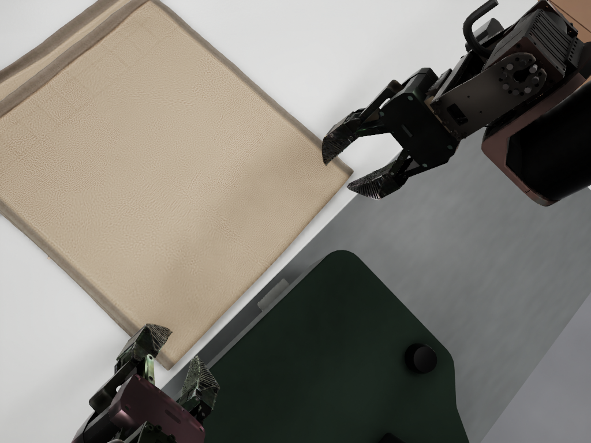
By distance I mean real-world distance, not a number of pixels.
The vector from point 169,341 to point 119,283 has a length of 4 inches.
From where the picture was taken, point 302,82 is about 25 inches away.
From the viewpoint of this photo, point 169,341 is 20 inches away.
